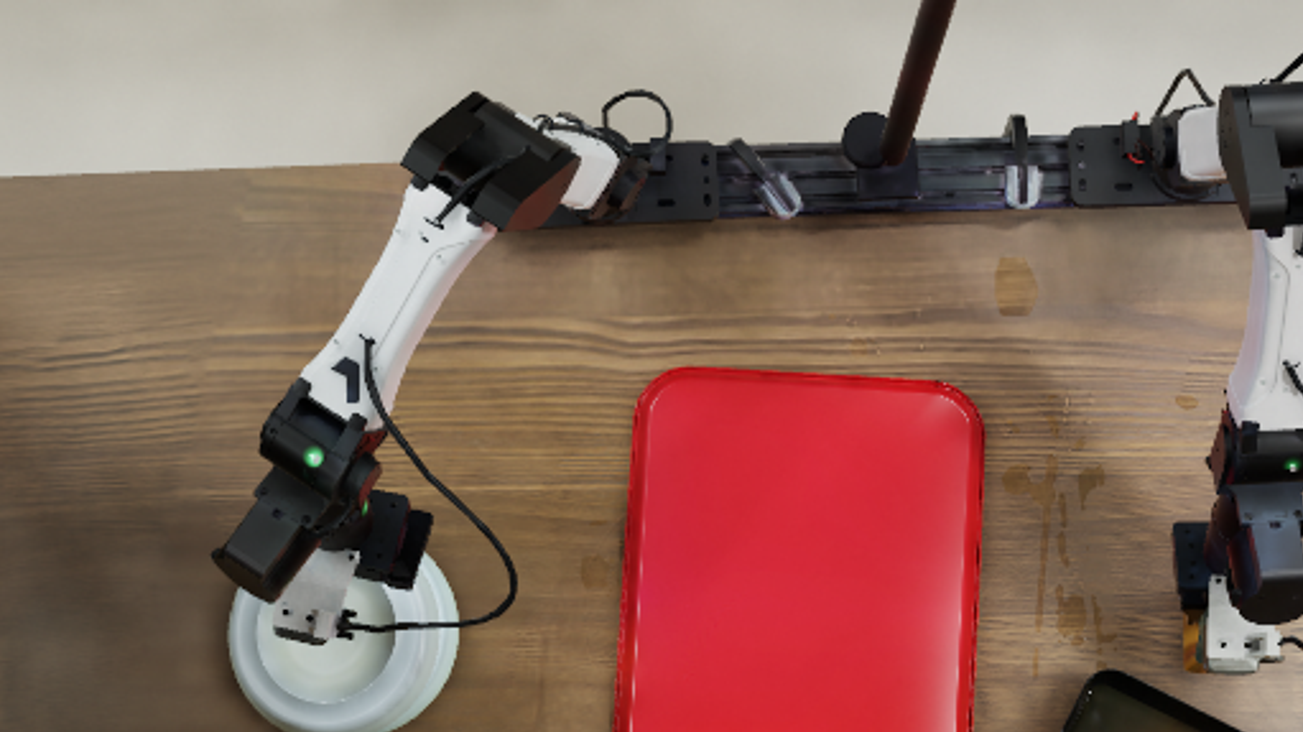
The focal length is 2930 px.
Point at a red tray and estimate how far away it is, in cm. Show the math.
Position in the image: (778, 679)
Edges: (620, 601), (976, 622)
Apparent size = sqrt((976 - 620)**2 + (622 - 601)**2) = 357 px
Actual size ~ 29.9 cm
Distance from the camera = focal length * actual size / apparent size = 2930 * 29.9 / 357 = 245.4 cm
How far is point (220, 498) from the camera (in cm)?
250.0
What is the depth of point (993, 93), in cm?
331.1
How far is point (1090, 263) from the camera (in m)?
2.516
